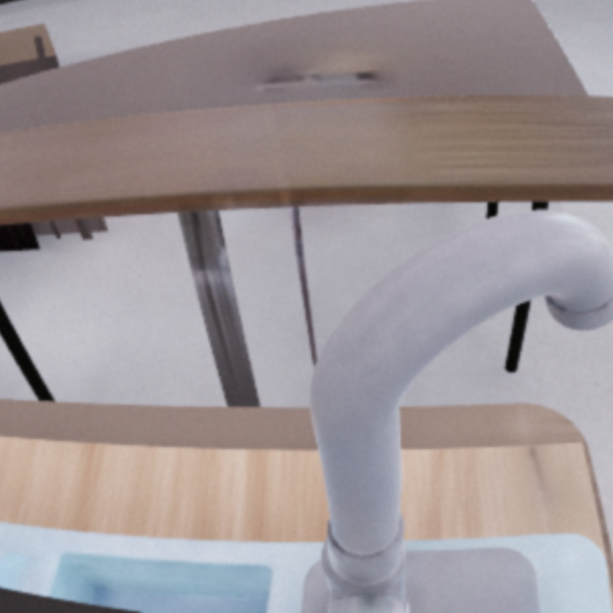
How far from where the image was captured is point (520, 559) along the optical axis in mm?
221

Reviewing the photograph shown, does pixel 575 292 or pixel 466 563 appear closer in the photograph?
pixel 575 292

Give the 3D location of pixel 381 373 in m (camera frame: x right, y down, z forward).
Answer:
(0.014, 0.013, 0.121)

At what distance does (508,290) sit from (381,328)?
27mm

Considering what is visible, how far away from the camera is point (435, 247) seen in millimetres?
124

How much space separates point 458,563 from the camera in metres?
0.224

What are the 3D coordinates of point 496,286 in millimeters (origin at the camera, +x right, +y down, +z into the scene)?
(37, -4, 120)

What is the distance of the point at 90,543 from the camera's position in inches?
10.06

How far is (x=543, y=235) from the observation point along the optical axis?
0.124 metres

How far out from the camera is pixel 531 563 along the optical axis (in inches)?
8.63

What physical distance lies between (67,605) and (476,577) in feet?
0.671

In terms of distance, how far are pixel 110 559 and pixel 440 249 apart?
0.209 m

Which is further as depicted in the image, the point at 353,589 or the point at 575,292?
the point at 353,589

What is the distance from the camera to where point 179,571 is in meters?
0.255

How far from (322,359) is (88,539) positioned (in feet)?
0.611

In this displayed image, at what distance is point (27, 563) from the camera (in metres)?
0.242
